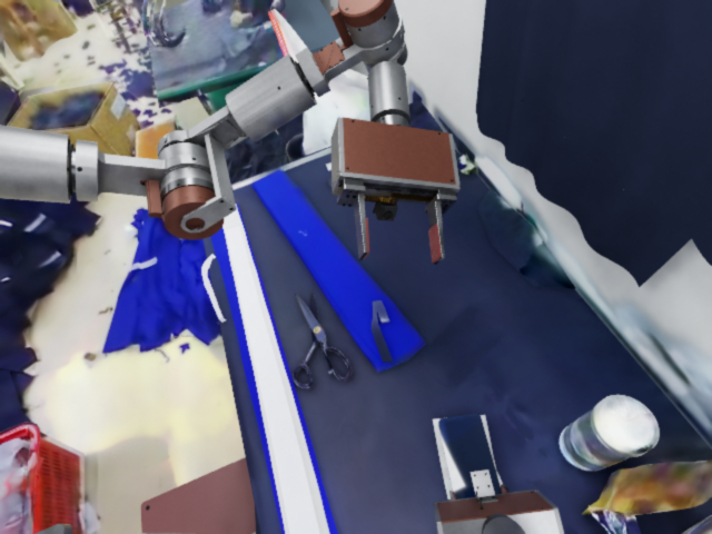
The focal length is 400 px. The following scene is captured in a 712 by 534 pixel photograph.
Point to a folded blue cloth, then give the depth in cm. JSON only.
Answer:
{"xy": [293, 218], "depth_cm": 110.5}

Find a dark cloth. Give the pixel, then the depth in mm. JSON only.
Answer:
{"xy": [518, 240], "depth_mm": 926}

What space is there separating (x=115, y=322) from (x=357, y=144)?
1.905 m

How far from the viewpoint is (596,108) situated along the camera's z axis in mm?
611

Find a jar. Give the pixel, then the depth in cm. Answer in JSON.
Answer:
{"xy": [595, 456], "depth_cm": 60.8}

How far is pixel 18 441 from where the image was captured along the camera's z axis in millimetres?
1354

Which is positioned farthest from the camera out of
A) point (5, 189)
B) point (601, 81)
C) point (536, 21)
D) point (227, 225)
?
point (227, 225)

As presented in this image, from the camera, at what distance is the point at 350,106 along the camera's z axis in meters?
1.181

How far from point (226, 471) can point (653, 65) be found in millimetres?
1347

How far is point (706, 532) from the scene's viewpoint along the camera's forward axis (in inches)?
19.86

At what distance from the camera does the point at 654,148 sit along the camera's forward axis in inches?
20.83

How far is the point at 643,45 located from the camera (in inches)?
19.78

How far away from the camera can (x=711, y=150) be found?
0.478 metres

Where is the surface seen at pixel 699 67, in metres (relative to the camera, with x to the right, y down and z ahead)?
(0.381, -0.222, 0.447)

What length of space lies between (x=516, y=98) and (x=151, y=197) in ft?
2.163

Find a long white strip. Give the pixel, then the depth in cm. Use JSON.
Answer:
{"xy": [292, 458], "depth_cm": 76.4}

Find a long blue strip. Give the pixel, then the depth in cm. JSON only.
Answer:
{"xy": [220, 240], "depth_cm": 111.4}

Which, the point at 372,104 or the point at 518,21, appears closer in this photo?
the point at 372,104

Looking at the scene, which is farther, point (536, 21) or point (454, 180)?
point (536, 21)

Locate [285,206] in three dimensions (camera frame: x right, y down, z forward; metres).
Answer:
(-0.200, -0.171, 1.137)

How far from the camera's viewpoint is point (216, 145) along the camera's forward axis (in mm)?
572

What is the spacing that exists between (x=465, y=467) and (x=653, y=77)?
2.067 feet
